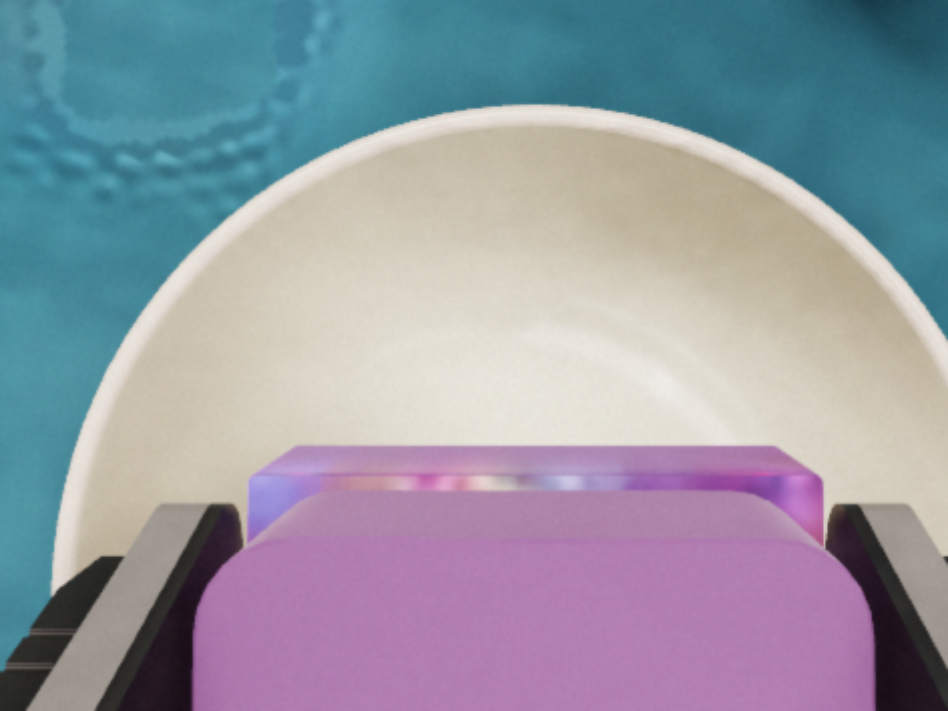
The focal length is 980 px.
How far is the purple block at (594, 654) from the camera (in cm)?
8.4
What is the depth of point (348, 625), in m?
0.084
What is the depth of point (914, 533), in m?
0.092
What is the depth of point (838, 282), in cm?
13.2
